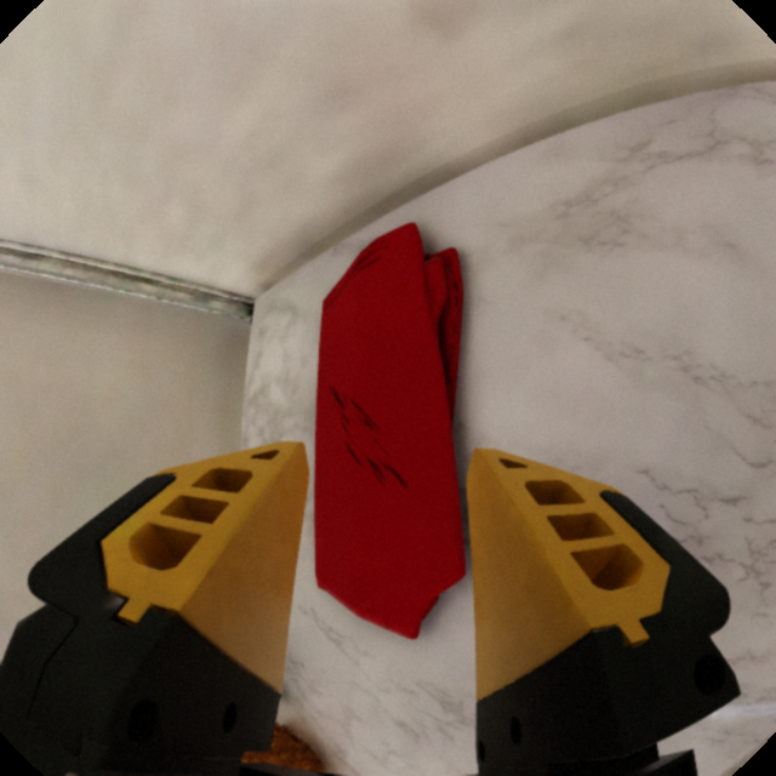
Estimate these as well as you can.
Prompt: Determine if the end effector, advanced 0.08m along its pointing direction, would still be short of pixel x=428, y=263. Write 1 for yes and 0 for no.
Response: 1

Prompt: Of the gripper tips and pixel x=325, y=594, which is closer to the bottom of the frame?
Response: Pixel x=325, y=594

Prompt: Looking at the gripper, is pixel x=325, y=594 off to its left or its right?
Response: Left

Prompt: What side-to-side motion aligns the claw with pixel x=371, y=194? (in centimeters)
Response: 1.9cm to the left

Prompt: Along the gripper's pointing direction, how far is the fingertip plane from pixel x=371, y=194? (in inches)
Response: Approximately 8.8in

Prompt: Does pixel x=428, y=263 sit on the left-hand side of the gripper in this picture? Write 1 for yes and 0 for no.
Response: 0

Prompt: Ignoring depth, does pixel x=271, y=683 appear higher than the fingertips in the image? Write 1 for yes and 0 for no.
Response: 0

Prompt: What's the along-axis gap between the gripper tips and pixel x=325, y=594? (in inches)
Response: Approximately 1.8in

